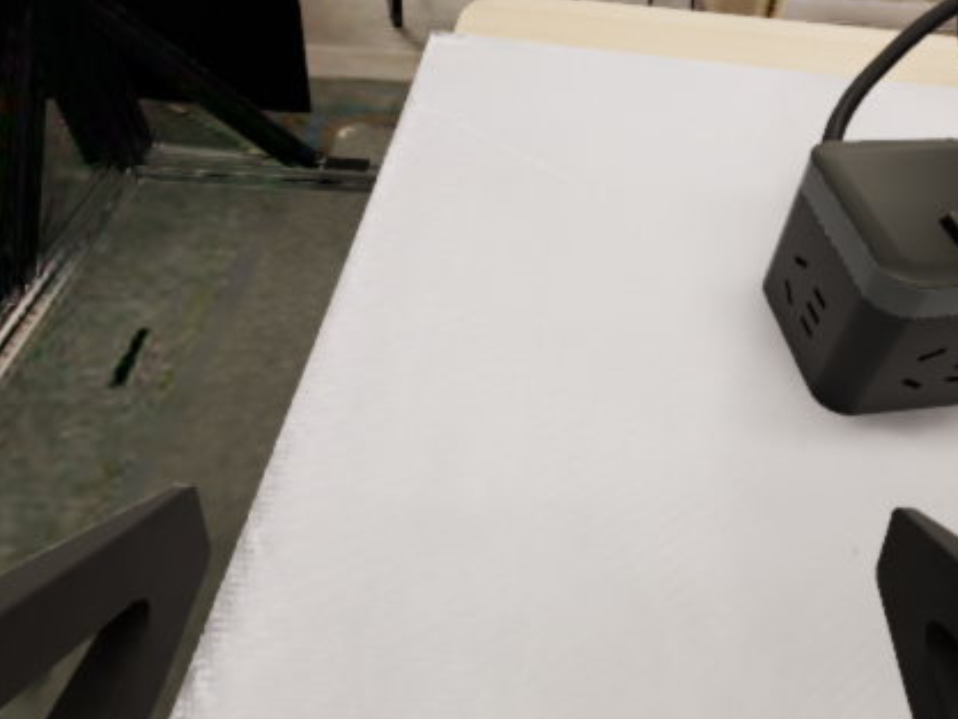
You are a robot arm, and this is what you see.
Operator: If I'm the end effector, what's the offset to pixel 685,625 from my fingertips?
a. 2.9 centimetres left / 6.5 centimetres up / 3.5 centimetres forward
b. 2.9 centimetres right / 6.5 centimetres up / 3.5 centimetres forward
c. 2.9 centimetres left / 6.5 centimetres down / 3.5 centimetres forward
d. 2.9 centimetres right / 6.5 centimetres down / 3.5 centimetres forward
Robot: d
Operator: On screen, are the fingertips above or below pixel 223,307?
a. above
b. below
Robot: b
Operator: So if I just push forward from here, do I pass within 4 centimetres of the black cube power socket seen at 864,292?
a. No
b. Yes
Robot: a
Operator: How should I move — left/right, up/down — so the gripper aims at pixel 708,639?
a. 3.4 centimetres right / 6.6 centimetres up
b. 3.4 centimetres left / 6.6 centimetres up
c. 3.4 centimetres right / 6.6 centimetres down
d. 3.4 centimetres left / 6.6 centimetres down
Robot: c
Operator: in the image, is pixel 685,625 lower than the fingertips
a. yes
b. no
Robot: a
